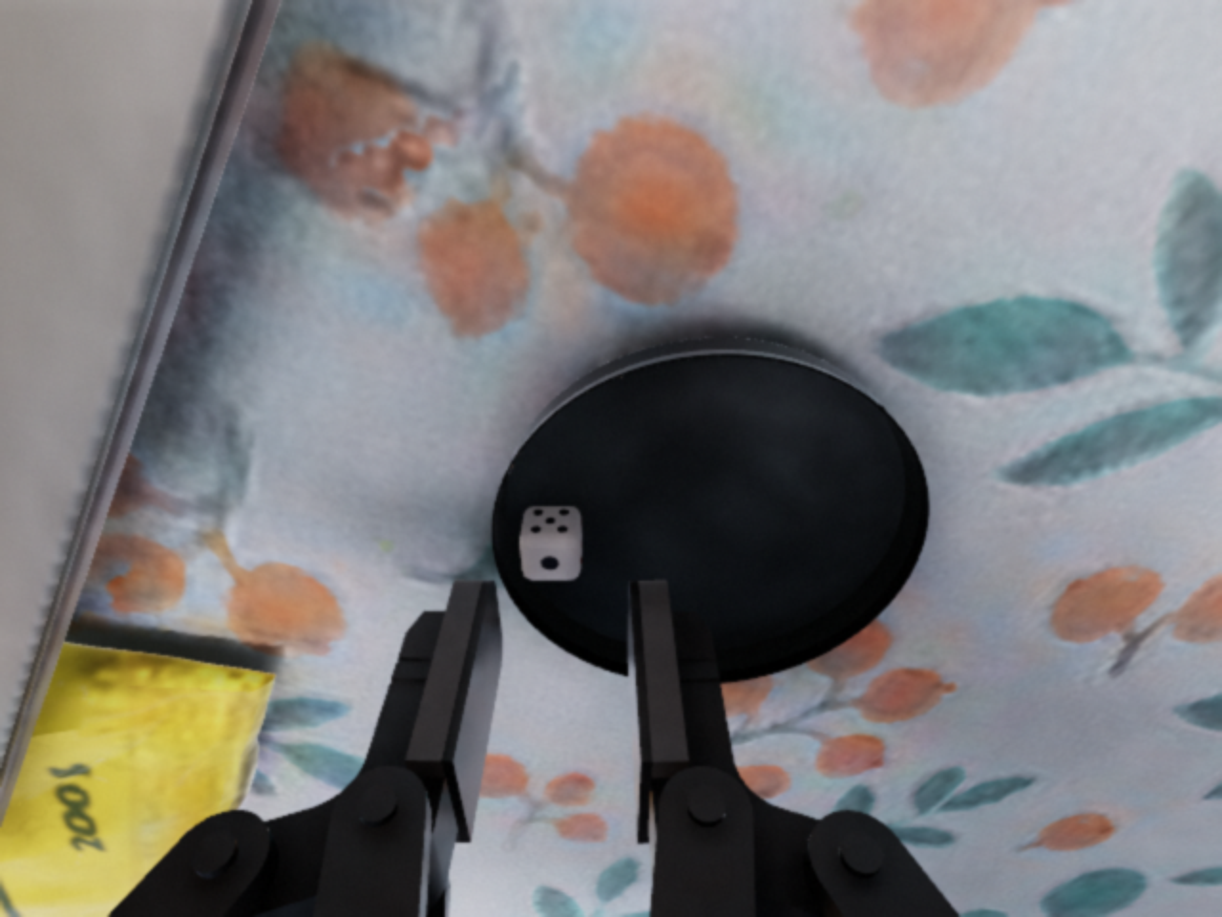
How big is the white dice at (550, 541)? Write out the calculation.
True size: about 1.4 cm
Endpoints: (550, 506), (550, 580)
Size in the image = 580 - 506 = 74 px
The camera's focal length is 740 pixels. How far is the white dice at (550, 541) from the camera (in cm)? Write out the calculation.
Distance = focal length * true size / size in the image = 740 * 1.4 / 74 = 14.0 cm
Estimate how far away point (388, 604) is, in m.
0.17
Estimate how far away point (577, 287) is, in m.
0.13
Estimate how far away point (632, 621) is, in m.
0.12
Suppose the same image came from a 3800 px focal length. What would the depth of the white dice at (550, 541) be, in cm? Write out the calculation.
Distance = focal length * true size / size in the image = 3800 * 1.4 / 74 = 71.9 cm
